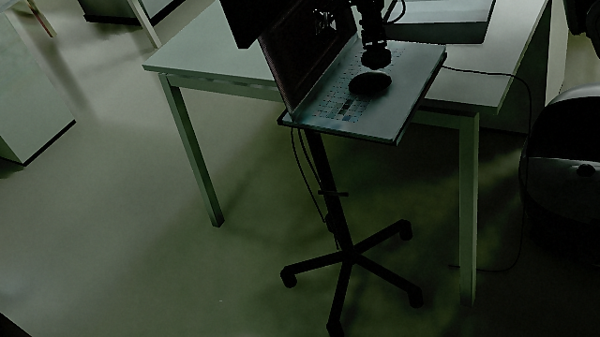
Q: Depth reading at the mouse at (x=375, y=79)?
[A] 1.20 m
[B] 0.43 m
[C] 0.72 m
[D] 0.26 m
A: A
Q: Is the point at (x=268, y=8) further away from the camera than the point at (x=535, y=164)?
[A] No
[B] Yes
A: A
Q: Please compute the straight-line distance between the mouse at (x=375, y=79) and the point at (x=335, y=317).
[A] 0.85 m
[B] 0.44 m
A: A
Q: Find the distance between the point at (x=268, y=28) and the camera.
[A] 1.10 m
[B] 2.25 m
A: A
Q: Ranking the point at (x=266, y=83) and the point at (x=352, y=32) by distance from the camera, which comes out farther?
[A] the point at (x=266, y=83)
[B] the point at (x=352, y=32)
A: A
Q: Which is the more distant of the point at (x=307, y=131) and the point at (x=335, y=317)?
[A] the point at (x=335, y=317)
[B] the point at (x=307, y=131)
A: A
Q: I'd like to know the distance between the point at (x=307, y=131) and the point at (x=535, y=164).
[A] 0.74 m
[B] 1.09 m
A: A
